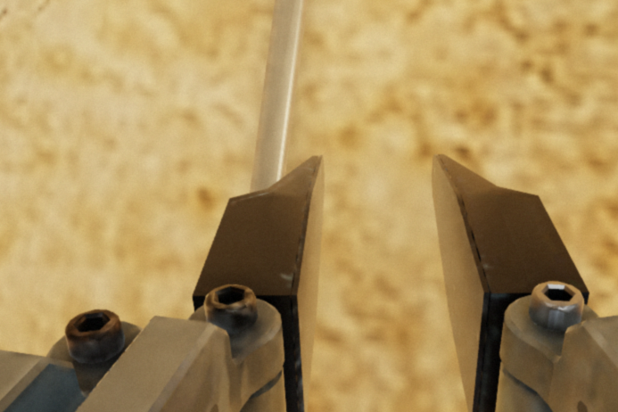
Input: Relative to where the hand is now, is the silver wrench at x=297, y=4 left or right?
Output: left
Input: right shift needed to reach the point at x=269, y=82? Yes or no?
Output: No
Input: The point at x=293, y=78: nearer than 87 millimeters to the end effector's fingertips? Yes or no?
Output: Yes
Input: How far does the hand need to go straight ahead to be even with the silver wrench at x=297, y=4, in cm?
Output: 4.8
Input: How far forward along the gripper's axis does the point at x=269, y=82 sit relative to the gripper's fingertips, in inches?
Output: 1.5
